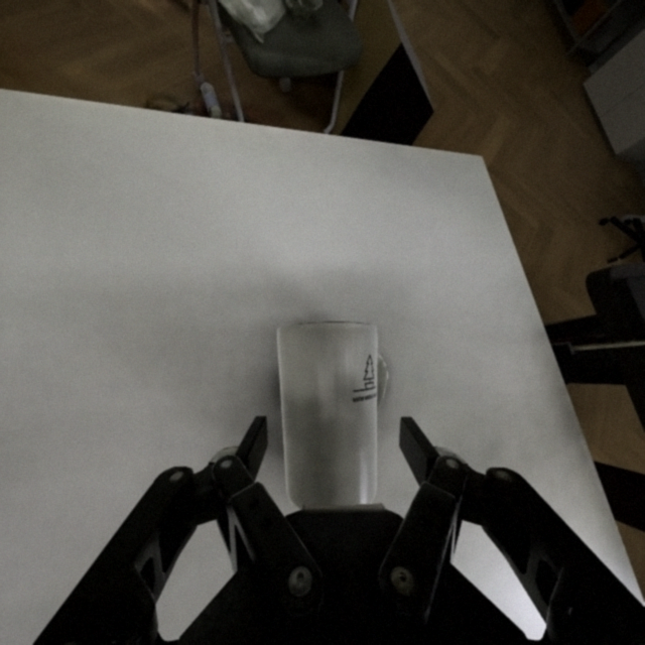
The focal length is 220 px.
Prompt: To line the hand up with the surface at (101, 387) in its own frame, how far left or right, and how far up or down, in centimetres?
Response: 18.4 cm left, then 1.3 cm up

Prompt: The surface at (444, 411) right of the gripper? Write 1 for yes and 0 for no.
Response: 1

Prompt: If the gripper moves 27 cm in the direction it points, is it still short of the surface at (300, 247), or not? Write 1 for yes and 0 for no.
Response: 0

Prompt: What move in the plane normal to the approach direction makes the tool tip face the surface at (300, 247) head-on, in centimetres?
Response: 3.2 cm left, then 13.9 cm up

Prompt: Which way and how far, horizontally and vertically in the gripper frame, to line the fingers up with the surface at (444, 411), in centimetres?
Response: 13.3 cm right, then 4.7 cm down

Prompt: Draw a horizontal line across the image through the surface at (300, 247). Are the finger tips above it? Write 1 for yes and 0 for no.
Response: 0

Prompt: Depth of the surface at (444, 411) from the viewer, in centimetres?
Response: 25.5 cm

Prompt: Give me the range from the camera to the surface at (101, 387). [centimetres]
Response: 17.7 cm

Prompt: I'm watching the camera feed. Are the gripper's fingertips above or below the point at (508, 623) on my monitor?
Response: above

